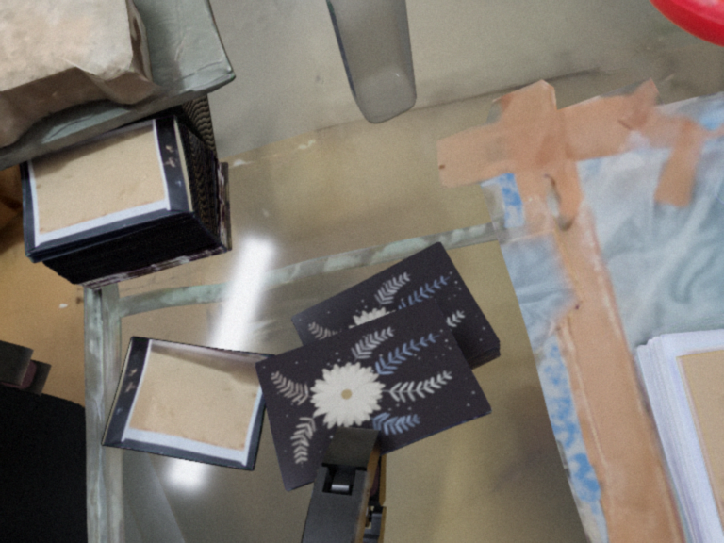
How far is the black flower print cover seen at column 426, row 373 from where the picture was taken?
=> 0.538 metres
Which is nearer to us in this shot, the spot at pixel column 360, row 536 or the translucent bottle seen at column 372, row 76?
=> the spot at pixel column 360, row 536
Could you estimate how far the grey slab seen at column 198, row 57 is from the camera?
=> 0.646 metres
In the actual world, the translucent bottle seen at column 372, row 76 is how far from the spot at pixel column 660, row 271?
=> 0.362 metres
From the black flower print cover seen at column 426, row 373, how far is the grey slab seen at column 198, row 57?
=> 0.386 metres
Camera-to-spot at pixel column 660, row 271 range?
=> 0.663 metres
